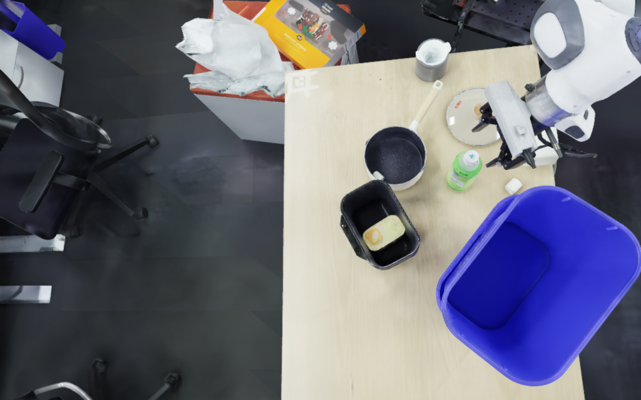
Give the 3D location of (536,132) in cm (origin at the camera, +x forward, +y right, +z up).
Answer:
(73.8, 39.3, 12.3)

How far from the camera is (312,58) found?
1.423 metres

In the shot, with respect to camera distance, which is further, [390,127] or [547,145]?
[390,127]

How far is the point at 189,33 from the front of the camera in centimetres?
123.2

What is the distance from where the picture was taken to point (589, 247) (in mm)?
722

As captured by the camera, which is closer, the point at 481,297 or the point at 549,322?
the point at 549,322

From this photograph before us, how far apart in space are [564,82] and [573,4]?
4.41 inches

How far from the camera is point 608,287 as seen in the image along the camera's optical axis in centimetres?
63.1

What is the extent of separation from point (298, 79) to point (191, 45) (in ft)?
1.144

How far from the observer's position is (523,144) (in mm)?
672

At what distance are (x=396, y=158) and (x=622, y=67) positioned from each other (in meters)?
0.617

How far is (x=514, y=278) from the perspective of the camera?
0.901m

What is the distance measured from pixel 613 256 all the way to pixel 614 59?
0.309 metres

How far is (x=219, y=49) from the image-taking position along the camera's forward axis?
1.282m

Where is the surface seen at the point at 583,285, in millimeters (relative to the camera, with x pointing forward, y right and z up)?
(700, 455, -149)

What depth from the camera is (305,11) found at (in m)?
1.473

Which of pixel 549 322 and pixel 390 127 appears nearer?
pixel 549 322
